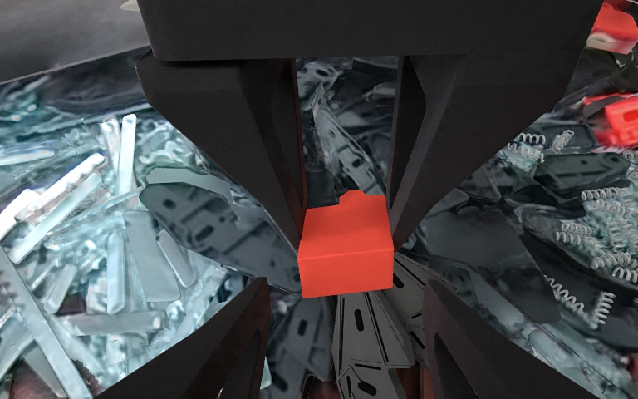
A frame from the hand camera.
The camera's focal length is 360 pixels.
With the red block seen at (336, 258) as zero, what's the depth of the translucent strip seen at (80, 326) in inches? Tell me briefly.
4.7in.
Next: the dark angular plate seen at (516, 268) or point (84, 262), which is closer to the camera? Tell me briefly.
The dark angular plate seen at (516, 268) is closest.
In three-dimensional space, how far apart are the red block seen at (336, 258) and the dark angular plate seen at (516, 268) in inches? Tell me briefly.
Around 5.9in, point to point.
How much depth separates point (217, 91) from point (595, 102) in inches? Tell me briefly.
Point (595, 102) is farther by 8.8in.
